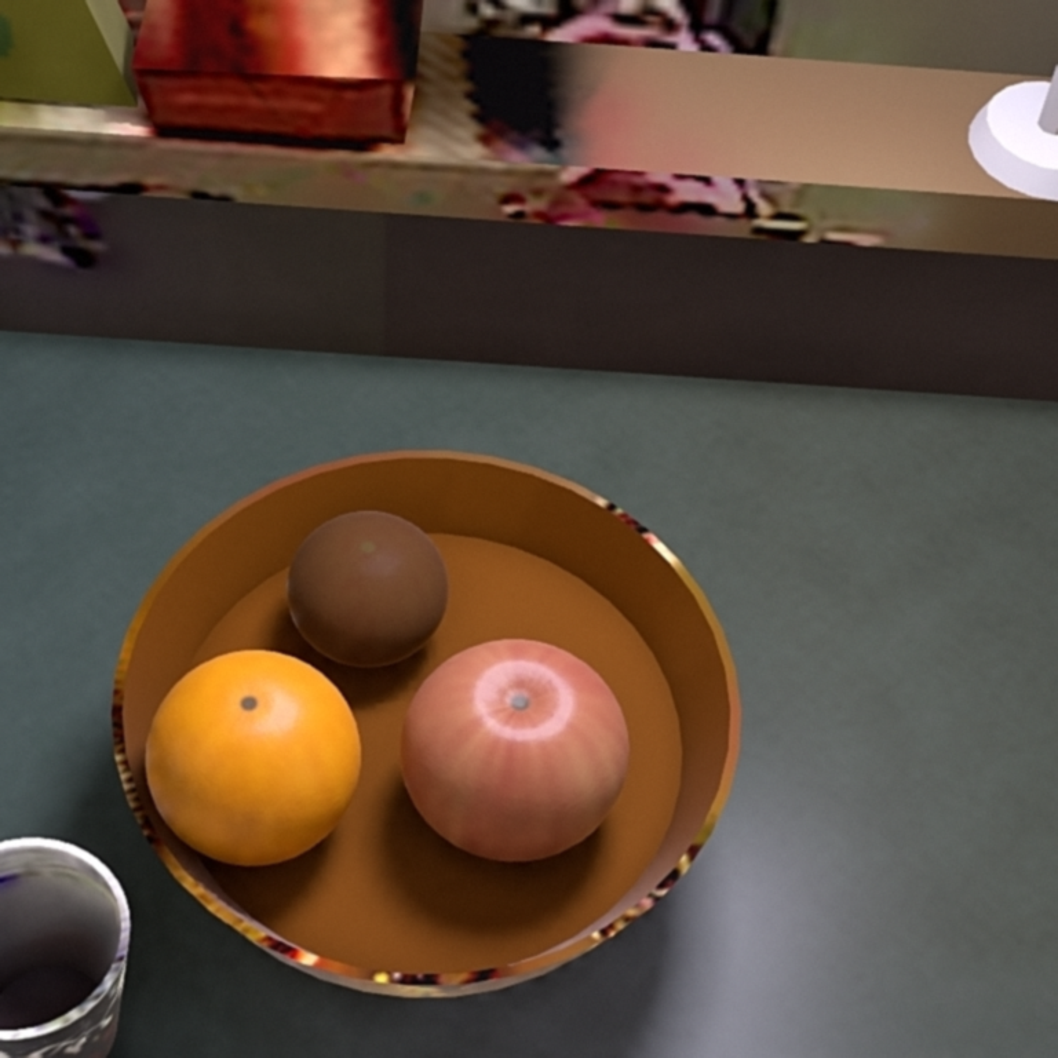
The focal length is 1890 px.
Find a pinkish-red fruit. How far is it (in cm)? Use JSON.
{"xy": [518, 769], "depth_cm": 65.6}
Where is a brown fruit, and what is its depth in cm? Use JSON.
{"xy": [349, 612], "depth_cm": 71.9}
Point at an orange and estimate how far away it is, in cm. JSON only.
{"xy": [256, 791], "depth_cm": 65.0}
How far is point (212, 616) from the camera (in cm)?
76.2
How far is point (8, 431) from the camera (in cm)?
90.5
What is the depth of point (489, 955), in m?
0.69
